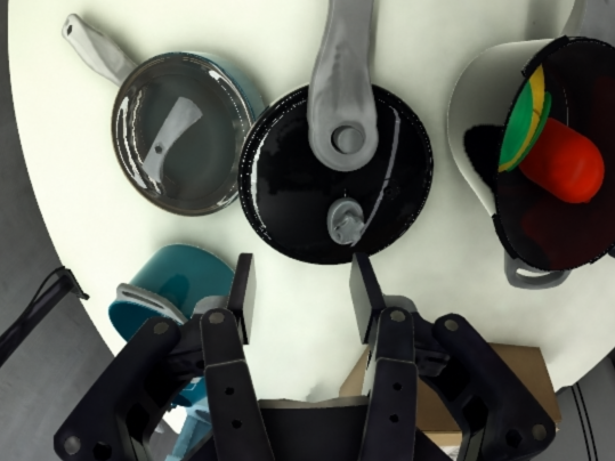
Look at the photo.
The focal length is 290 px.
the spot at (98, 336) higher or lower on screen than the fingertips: lower
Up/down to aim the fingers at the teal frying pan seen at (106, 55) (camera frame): up
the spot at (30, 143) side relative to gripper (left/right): left
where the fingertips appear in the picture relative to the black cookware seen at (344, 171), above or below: below
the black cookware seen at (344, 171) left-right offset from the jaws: 0.023 metres to the right
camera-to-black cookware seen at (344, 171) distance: 0.153 metres
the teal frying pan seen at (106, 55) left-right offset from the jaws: 0.135 metres to the left
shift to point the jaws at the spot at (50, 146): 0.269 metres to the left; 0.054 metres up
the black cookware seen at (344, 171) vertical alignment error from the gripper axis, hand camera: 0.034 metres up
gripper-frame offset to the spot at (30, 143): 0.317 metres to the left; 0.063 metres up; 0.143 metres forward
